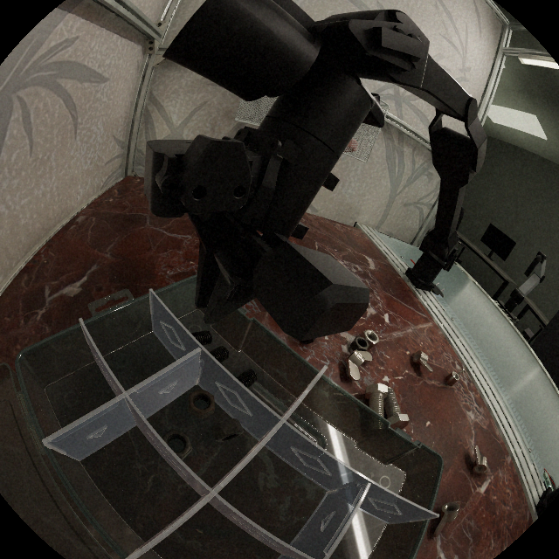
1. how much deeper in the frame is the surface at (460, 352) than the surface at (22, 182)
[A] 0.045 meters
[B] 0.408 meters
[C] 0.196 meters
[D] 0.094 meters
[C] 0.196 meters
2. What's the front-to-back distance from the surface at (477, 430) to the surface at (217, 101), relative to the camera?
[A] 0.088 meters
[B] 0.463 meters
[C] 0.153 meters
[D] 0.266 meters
[D] 0.266 meters
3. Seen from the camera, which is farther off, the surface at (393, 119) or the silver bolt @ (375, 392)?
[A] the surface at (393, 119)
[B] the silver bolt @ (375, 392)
[A] the surface at (393, 119)
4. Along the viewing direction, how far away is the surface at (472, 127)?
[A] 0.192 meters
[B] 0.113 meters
[A] 0.192 meters
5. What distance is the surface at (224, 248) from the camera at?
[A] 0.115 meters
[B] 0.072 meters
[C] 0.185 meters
[C] 0.185 meters
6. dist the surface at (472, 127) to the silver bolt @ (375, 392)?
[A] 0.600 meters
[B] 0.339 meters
[B] 0.339 meters
